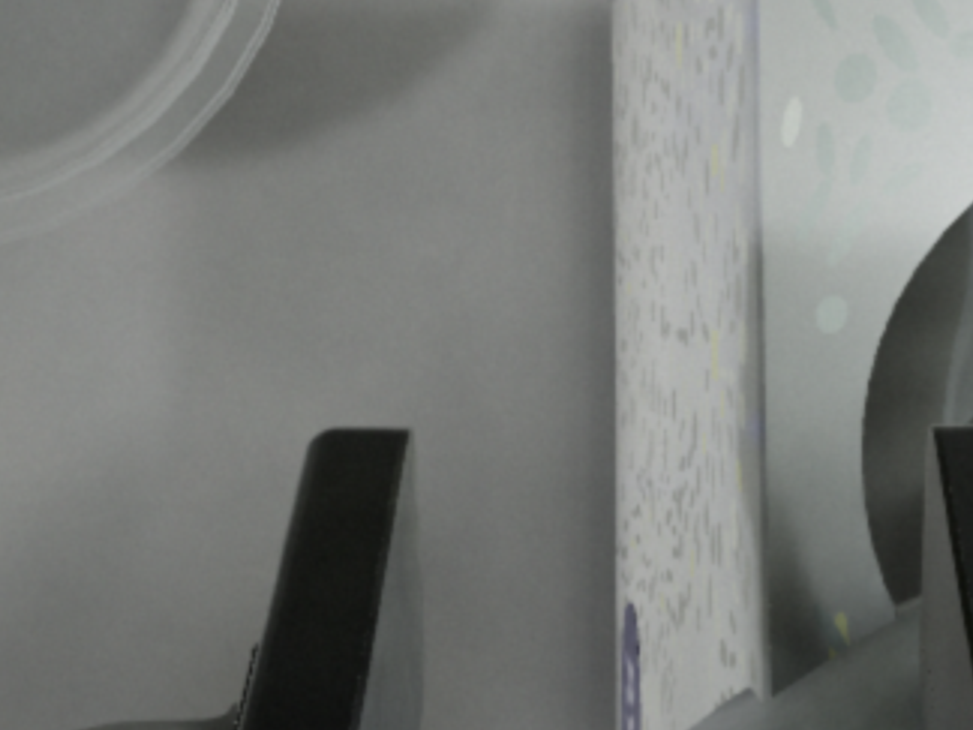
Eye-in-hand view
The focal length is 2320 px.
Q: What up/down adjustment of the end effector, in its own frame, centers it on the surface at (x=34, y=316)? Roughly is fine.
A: The up/down offset of the surface at (x=34, y=316) from the tool axis, in gripper coordinates, is 6 centimetres down.
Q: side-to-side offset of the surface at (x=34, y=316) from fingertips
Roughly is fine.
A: The side offset from the fingertips to the surface at (x=34, y=316) works out to 8 centimetres left.
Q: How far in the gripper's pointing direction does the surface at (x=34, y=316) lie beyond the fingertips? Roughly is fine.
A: Only counting the approach direction, the surface at (x=34, y=316) is forward of the fingertip plane by 13 centimetres.
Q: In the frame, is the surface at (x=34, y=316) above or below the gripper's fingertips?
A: In the frame, the surface at (x=34, y=316) is above the gripper's fingertips.
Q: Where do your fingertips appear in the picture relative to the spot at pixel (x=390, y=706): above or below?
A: The fingertips appear above the spot at pixel (x=390, y=706) in the picture.
